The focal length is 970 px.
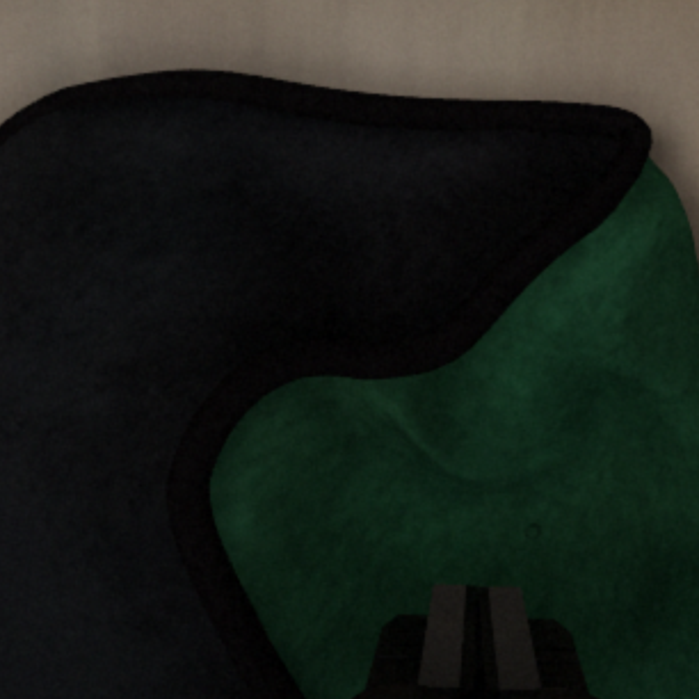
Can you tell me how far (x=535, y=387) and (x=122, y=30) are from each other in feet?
0.380

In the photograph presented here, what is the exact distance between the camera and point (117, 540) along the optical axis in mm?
188

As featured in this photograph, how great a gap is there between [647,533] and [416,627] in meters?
0.087

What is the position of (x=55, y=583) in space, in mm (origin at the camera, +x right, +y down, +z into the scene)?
(-54, 44, 190)

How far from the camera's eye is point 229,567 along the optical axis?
18.0cm

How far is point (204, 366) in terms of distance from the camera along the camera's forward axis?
0.193m

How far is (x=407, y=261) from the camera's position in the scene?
0.653 feet

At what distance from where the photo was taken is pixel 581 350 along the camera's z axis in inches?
7.18

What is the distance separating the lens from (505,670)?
0.118m

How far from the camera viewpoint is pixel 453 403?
19.3 cm

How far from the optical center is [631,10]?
0.200m

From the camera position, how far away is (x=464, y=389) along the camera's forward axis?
19.2 cm

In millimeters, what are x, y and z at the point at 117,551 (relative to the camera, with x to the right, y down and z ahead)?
(-42, 38, 188)

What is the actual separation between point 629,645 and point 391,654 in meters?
0.097

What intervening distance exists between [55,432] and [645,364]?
116 millimetres

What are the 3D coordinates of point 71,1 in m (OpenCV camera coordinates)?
(-0.058, -0.074, 0.215)
